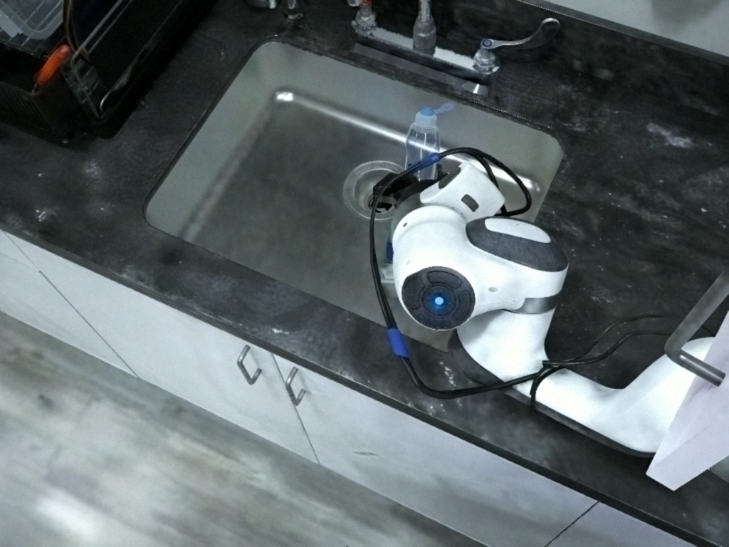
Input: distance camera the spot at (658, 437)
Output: Around 26.9 inches.
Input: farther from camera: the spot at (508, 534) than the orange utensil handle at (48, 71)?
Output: Yes.
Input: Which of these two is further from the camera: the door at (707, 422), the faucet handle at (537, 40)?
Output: The faucet handle.
